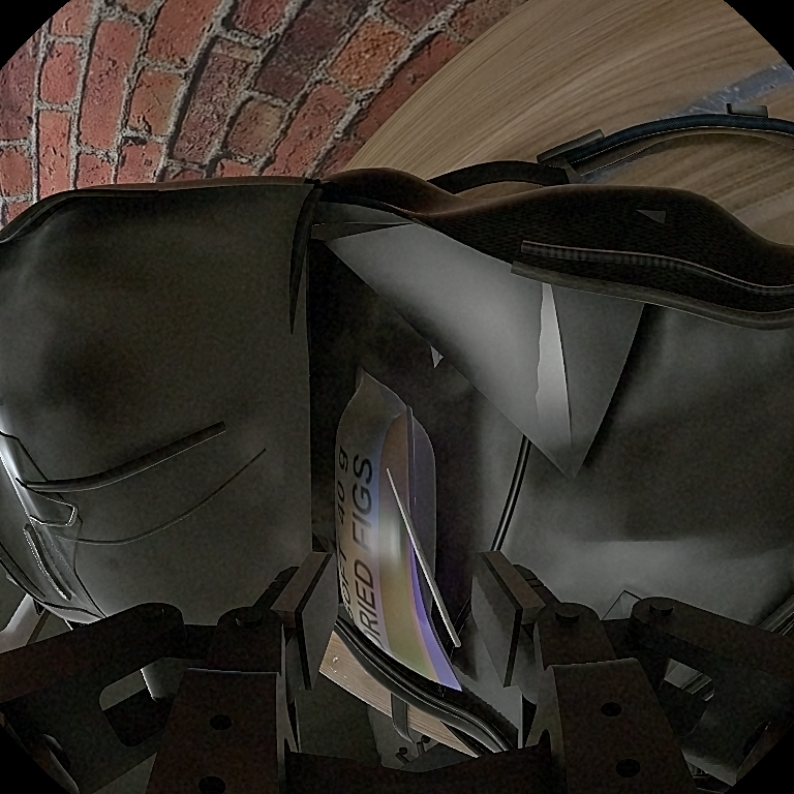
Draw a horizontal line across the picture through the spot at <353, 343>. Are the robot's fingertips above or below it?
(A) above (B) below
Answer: (B)
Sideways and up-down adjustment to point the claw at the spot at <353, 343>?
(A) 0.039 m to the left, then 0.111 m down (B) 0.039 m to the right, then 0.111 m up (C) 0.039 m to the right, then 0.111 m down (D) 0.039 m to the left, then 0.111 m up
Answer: (D)
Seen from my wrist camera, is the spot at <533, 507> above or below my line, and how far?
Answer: 0.011 m up
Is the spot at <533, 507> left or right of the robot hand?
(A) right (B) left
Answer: (A)
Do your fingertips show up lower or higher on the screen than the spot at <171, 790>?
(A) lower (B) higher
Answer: (B)
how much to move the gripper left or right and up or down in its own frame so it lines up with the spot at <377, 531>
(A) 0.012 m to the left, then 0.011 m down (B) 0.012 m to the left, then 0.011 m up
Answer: (A)
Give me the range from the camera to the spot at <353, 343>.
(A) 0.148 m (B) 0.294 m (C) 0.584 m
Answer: (B)
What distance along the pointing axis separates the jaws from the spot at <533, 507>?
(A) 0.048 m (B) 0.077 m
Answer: (A)
